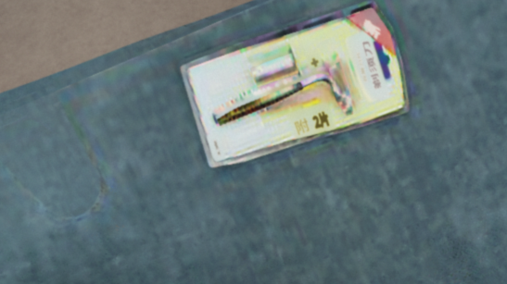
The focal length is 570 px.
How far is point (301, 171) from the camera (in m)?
0.519
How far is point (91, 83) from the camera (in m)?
0.529
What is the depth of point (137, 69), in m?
0.529
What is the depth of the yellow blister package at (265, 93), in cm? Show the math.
Actual size ≈ 19.8 cm
Edge pixels: (193, 116), (399, 52)
Size in the image = √((399 - 193)² + (116 - 52)²) = 216 px
Distance from the camera = focal length · actual size / size in the image = 570 · 19.8 / 216 = 52.2 cm
